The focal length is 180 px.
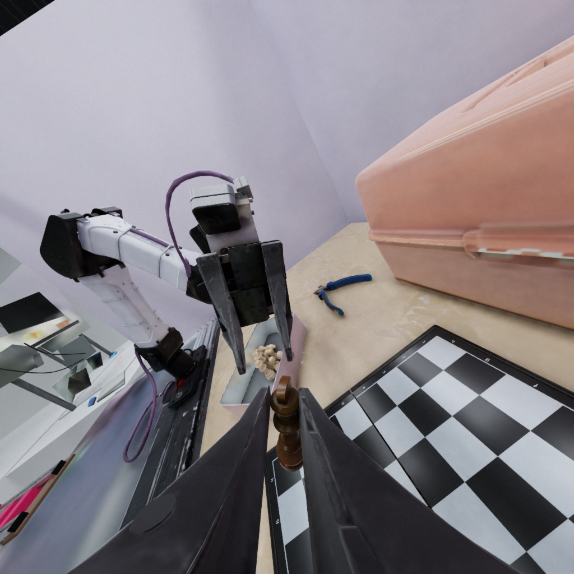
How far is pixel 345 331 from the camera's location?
33.8 centimetres

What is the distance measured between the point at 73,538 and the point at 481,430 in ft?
2.102

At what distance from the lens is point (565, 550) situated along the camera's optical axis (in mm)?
101

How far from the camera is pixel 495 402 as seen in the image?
0.514 ft

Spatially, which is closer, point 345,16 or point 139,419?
point 345,16

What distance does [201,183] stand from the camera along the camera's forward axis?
0.641 metres

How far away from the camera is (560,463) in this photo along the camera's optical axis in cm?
12.1

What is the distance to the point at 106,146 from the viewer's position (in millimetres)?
552

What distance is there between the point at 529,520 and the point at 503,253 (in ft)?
0.611

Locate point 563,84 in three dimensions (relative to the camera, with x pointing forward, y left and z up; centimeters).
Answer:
(10.4, -16.0, 11.7)

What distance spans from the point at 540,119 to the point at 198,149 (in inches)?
30.14

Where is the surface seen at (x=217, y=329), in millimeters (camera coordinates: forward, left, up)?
(746, 288, -175)

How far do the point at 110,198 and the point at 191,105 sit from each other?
1.306 feet

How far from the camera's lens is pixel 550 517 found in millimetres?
110

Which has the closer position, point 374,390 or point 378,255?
point 374,390

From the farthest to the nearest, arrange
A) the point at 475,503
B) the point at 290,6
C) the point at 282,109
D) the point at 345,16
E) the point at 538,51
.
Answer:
the point at 282,109 > the point at 290,6 > the point at 345,16 > the point at 538,51 > the point at 475,503

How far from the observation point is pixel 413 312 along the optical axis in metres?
0.287
